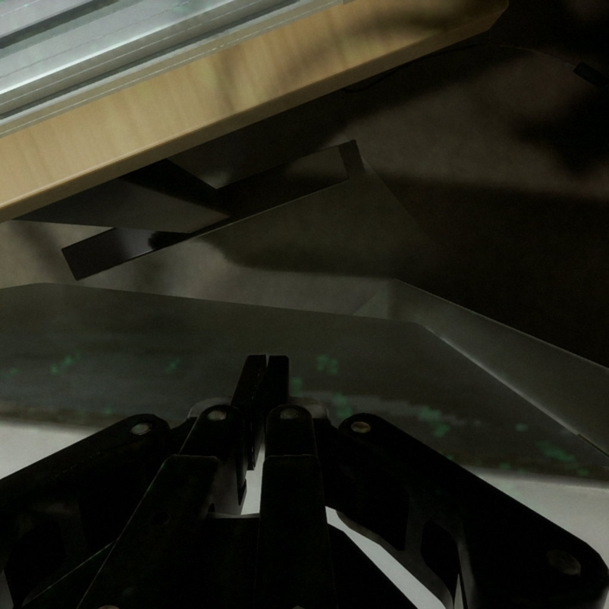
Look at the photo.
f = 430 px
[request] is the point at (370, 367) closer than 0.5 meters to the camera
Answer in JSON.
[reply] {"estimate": true}
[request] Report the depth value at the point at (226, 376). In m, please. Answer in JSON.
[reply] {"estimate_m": 0.304}
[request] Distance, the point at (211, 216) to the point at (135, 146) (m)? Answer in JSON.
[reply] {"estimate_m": 0.538}
